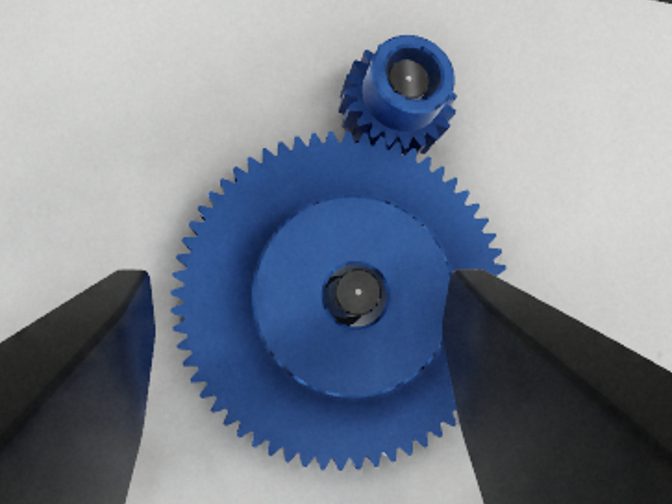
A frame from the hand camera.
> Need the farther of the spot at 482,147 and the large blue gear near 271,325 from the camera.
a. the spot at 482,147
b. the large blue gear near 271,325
a
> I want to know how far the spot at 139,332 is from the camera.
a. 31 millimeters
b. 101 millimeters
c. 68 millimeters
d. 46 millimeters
c
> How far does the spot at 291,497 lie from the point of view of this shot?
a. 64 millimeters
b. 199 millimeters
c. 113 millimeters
c
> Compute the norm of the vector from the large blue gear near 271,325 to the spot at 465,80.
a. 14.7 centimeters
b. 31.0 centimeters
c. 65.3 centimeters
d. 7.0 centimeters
d
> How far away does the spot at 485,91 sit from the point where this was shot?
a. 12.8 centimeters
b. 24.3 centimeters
a
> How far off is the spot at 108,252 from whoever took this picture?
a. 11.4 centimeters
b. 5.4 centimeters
a
